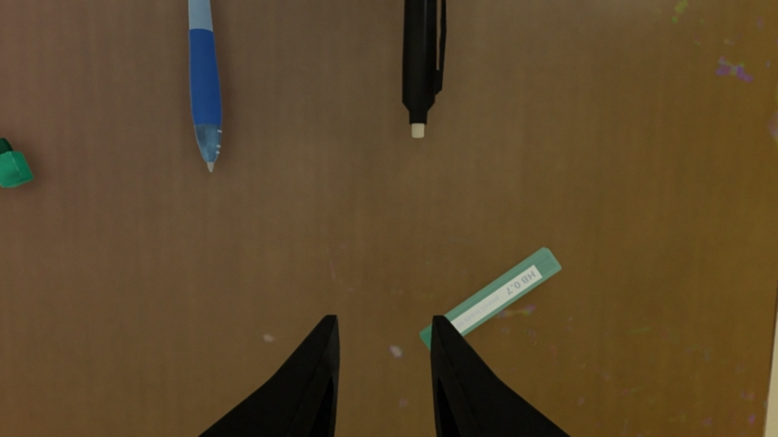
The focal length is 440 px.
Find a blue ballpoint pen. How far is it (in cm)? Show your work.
Pixel: (199, 39)
Edge pixels: (190, 86), (219, 84)
Apparent span = sqrt((219 - 190)**2 + (86 - 84)**2) = 29 px
True span ~ 1.1 cm
Distance = focal length * true span / apparent span = 440 * 1.1 / 29 = 16.7 cm
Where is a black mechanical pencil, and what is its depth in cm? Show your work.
Pixel: (422, 77)
Edge pixels: (402, 61), (443, 63)
Apparent span = sqrt((443 - 402)**2 + (63 - 61)**2) = 41 px
True span ~ 1.3 cm
Distance = focal length * true span / apparent span = 440 * 1.3 / 41 = 14.0 cm
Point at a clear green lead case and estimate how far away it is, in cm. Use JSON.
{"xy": [472, 309], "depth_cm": 18.4}
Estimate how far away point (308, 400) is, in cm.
7.5
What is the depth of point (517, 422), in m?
0.063
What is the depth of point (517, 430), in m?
0.062
